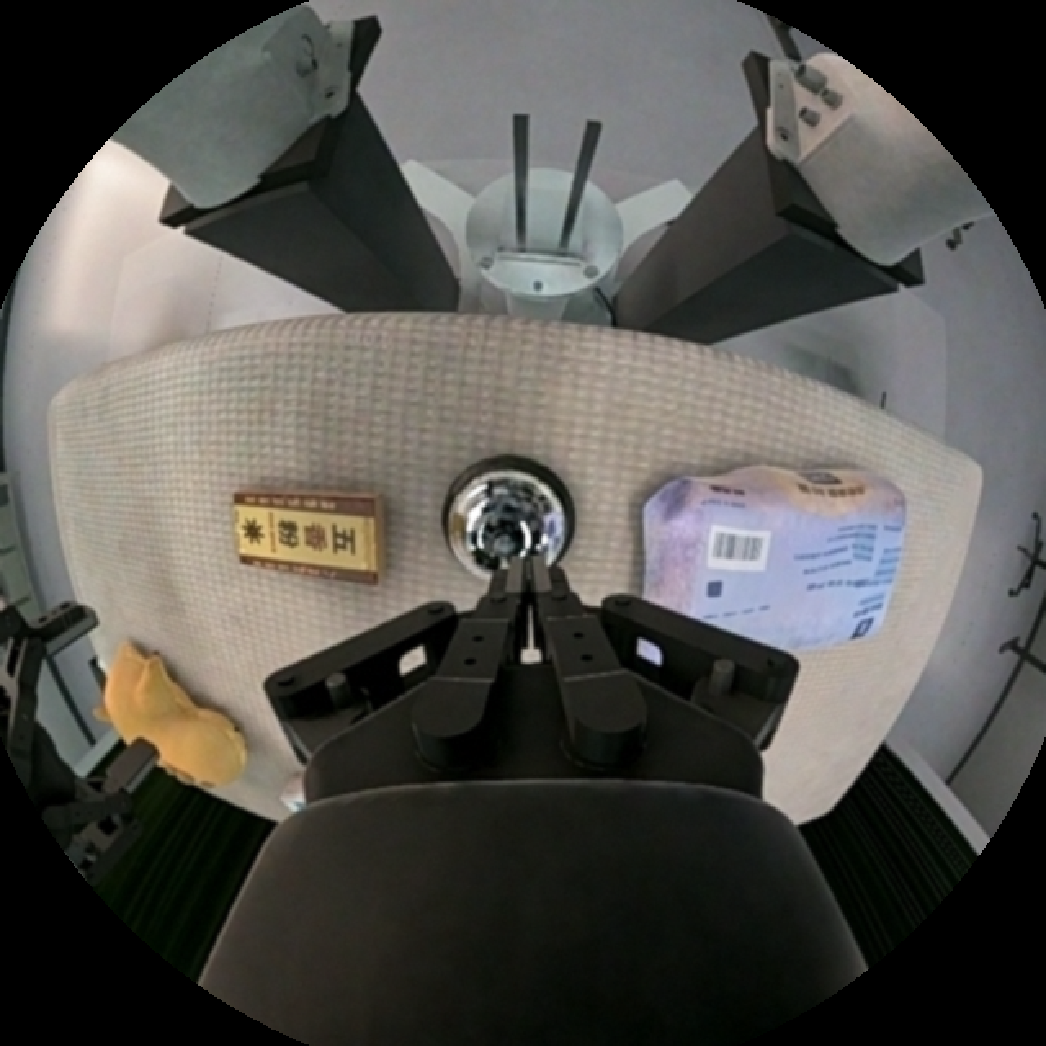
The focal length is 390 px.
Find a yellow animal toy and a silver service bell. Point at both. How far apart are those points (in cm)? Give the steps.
Yellow animal toy: at (169, 710), depth ≈ 24.8 cm
Silver service bell: at (473, 525), depth ≈ 20.5 cm
Gap in the image plane ≈ 38.7 cm
Depth gap = 24.8 - 20.5 = 4.3 cm
Distance = √(gap in the image plane² + depth gap²) = √(38.7² + 4.3²) = 38.9 cm
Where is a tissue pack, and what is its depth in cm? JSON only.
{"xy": [813, 577], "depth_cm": 19.5}
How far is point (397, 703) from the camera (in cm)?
7.0
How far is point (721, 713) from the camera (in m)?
0.069
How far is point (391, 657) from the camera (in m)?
0.090
